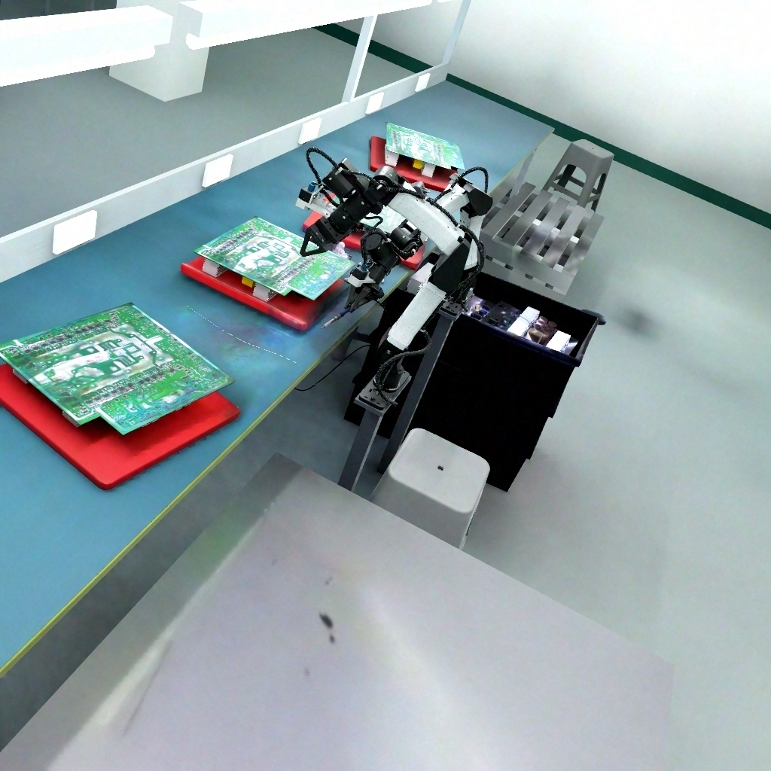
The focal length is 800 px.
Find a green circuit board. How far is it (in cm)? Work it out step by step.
Location: (260, 250)
Edges: (216, 237), (326, 289)
Size in the image = sqrt((326 - 216)^2 + (289 - 237)^2) = 122 px
Actual size: about 34.6 cm
Distance = focal length * actual size / size in the image = 800 * 34.6 / 122 = 226.9 cm
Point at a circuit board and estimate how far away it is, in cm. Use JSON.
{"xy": [133, 358], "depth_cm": 171.5}
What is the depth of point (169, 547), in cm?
242.6
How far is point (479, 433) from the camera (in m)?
3.014
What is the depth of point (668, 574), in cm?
303.6
